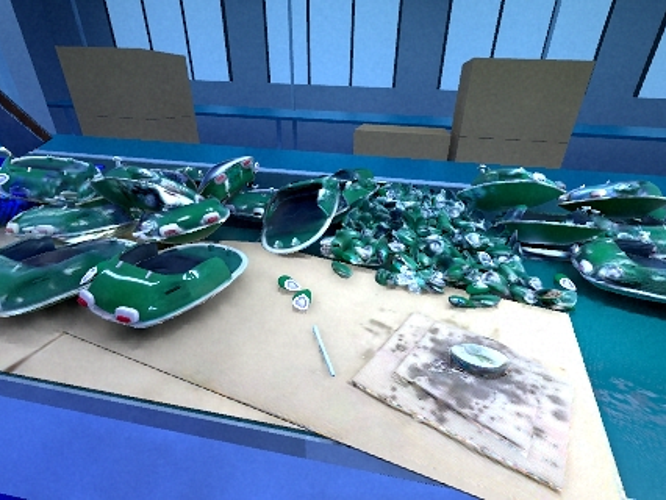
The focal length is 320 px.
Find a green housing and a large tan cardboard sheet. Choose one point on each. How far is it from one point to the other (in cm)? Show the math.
Green housing: at (146, 297), depth ≈ 32.0 cm
Large tan cardboard sheet: at (269, 350), depth ≈ 32.6 cm
Difference across the image ≈ 13.4 cm
Depth difference = 32.6 − 32.0 = 0.6 cm
Straight-line distance = √(difference across the image² + depth difference²) = √(13.4² + 0.6²) = 13.4 cm
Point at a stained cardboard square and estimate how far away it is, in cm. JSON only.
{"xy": [547, 411], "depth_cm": 27.1}
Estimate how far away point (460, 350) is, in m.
0.318
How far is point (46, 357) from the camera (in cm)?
30.9
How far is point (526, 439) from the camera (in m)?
0.245
